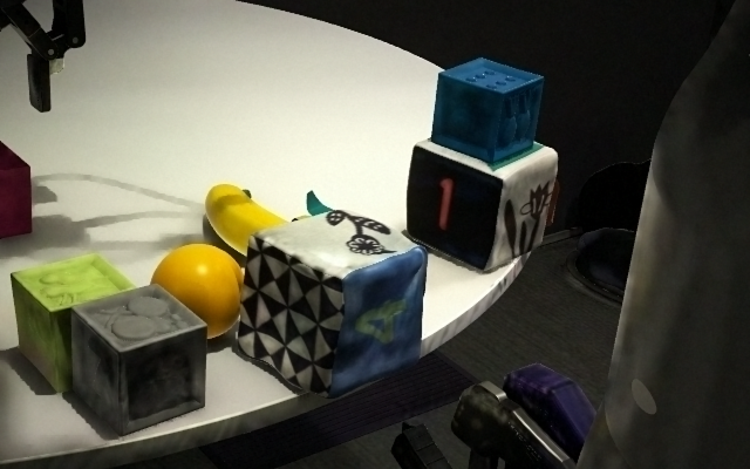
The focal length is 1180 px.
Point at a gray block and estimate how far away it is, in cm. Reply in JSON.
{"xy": [164, 347], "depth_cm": 62.8}
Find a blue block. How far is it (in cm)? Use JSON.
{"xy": [488, 97], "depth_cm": 80.7}
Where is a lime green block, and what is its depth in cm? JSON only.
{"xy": [42, 285], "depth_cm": 66.8}
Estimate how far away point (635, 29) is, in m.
2.526
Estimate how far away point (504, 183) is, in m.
0.807
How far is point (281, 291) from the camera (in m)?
0.675
